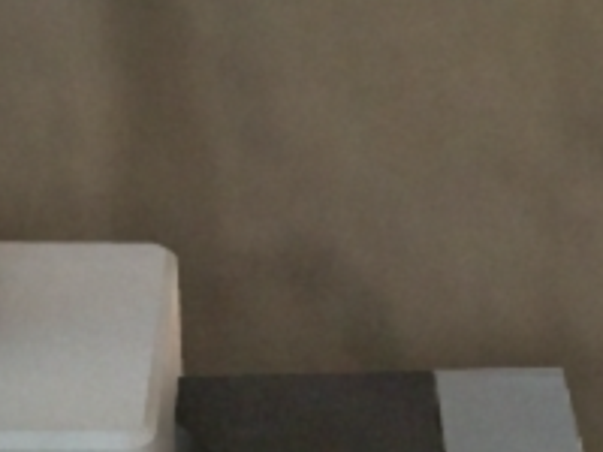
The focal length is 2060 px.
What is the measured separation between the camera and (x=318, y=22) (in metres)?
0.095

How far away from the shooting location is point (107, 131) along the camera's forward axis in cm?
9.8

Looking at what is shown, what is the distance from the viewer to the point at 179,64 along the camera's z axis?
0.316ft

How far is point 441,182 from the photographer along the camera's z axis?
0.327ft

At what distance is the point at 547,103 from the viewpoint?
98mm

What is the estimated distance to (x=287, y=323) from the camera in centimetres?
10.3

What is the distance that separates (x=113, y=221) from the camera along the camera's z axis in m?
0.100
